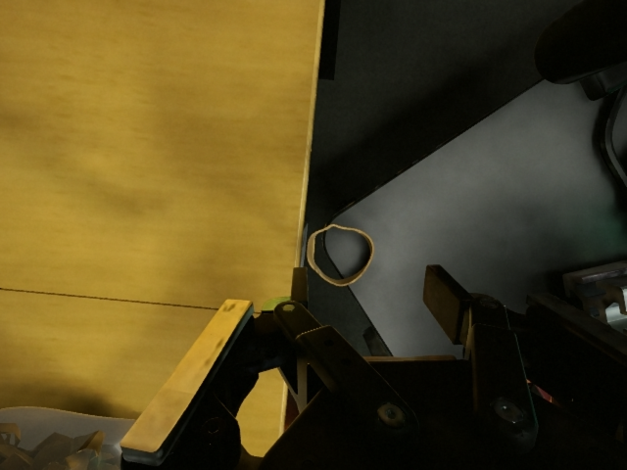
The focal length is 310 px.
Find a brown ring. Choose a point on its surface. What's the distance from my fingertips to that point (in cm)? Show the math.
Where the fingertips would meet: at (365, 279), depth ≈ 17.0 cm
Brown ring: at (342, 282), depth ≈ 20.7 cm
Ahead = object depth - fingertip depth = 20.7 - 17.0 = 3.7 cm
Right of the fingertips ≈ -0.9 cm
Down from the fingertips ≈ 0.8 cm
Total distance = √(ahead² + right² + down²) = √(3.7² + (-0.9)² + 0.8²) = 3.9 cm
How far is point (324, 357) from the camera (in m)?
0.085
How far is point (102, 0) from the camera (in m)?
0.204
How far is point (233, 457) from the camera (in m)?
0.068
